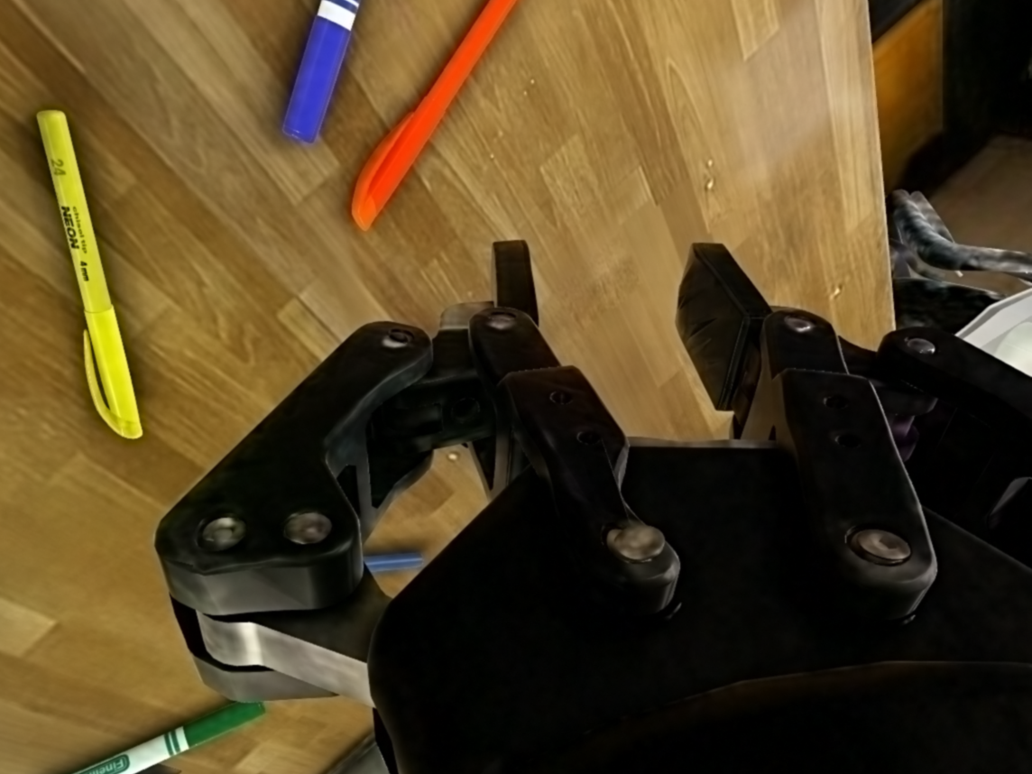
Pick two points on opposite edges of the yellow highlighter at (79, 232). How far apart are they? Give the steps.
Real span ~ 7.5 cm
Edge pixels: (49, 110), (99, 311)
Span in pixels = sqrt((99 - 49)**2 + (311 - 110)**2) = 207 px
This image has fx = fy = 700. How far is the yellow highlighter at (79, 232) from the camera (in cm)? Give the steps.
Distance from the camera = focal length * real span / span in pixels = 700 * 7.5 / 207 = 25.4 cm
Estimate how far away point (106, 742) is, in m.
0.41
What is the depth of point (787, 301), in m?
0.52
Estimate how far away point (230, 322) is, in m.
0.32
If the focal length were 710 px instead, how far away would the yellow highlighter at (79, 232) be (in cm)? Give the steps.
Distance from the camera = focal length * real span / span in pixels = 710 * 7.5 / 207 = 25.7 cm
